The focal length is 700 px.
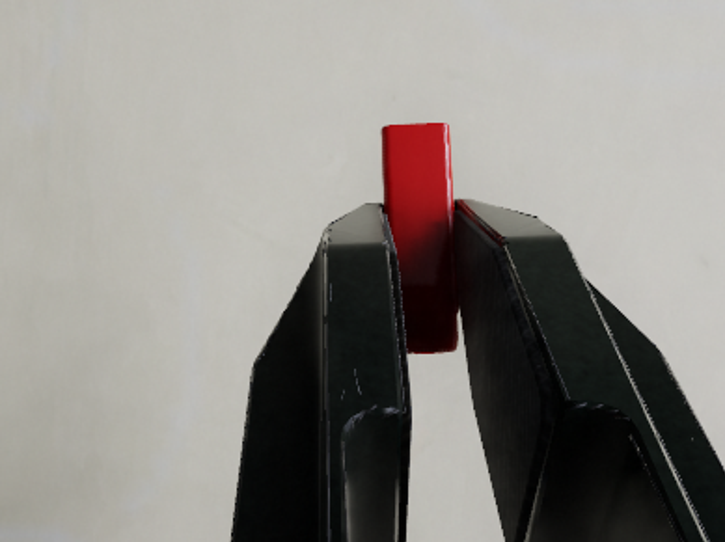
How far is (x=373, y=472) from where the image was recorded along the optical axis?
0.066m

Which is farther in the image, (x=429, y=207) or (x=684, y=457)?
(x=429, y=207)

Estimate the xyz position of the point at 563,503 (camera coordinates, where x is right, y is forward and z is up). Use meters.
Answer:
(0.020, 0.070, -0.023)

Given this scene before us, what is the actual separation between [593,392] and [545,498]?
0.014 metres

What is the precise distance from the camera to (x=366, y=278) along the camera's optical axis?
0.075 metres

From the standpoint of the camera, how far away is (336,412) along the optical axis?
0.198 feet

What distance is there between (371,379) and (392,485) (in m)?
0.012

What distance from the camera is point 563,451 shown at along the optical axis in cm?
6.5

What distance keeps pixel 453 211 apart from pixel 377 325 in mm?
42

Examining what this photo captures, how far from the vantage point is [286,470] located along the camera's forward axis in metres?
0.063

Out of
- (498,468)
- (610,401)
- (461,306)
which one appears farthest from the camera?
(461,306)

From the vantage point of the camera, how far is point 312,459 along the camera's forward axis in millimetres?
64

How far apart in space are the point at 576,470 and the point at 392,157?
5.6 centimetres

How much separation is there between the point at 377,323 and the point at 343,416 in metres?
0.012

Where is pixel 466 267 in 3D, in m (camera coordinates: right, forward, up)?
(0.014, 0.097, 0.001)

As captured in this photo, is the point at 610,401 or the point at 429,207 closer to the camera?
the point at 610,401

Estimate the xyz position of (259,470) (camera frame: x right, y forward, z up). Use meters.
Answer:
(-0.009, 0.063, -0.018)

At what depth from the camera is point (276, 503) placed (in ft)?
0.199

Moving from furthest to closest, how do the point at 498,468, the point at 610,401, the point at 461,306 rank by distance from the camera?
the point at 461,306 > the point at 498,468 > the point at 610,401

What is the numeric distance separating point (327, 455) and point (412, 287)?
0.165ft

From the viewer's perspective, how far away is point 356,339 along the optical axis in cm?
6.8

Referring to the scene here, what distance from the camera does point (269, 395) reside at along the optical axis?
0.071 m

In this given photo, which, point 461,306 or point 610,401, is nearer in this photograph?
point 610,401
